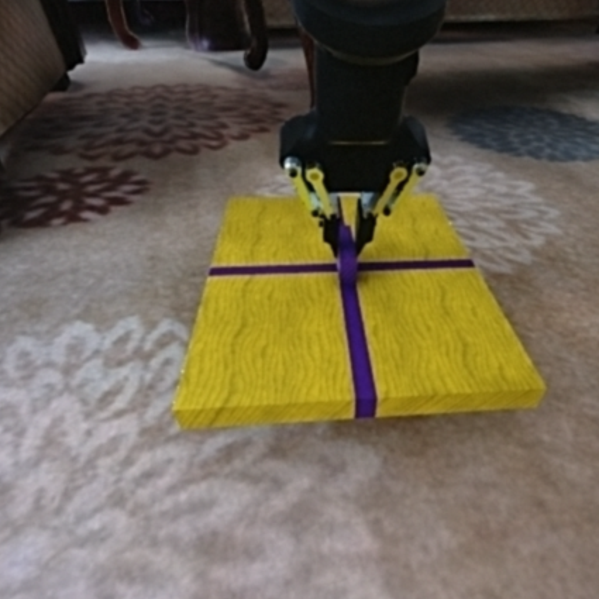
The 3D distance between pixel (464, 85) and pixel (331, 73) comes to 122.3cm.
The image puts pixel (331, 73) at a depth of 20.4cm.
The distance between the lens and pixel (114, 351) is 40.5cm.
Relative to the camera, pixel (439, 537) sits at a depth of 23.9cm.
Between pixel (371, 54) and pixel (69, 462), the one closer to the camera is pixel (371, 54).
Pixel (181, 591) appears at a camera distance of 23.3cm.
The range from the camera to pixel (464, 85) is 121.1cm.
The estimated distance from pixel (114, 351) to pixel (181, 591) is 23.4cm.
